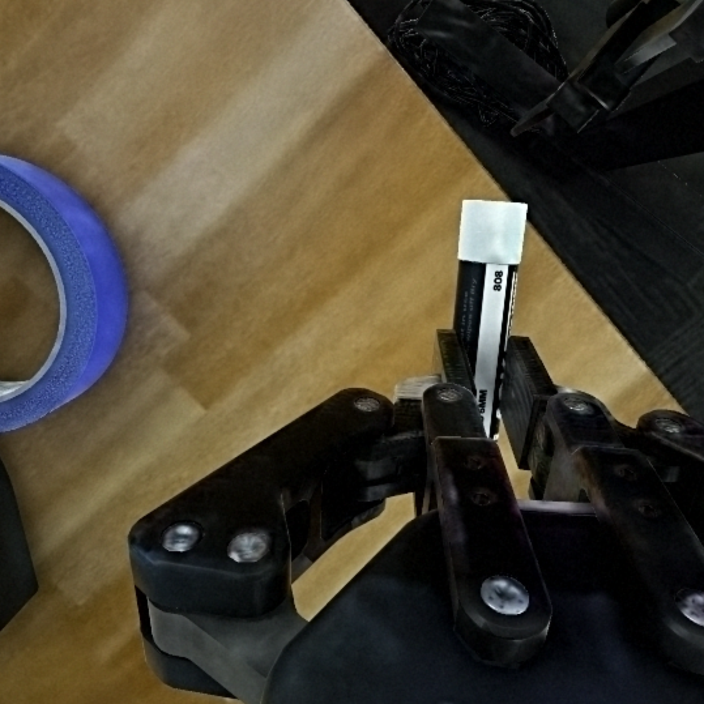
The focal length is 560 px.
- What is the depth value of the point at column 325, row 288?
- 0.225 metres
- Compare the depth of the point at column 182, row 391 and the point at column 597, row 615. Which is farther?
- The point at column 182, row 391
- How far away from the viewer does the point at column 440, row 140 sit?
- 0.209 metres
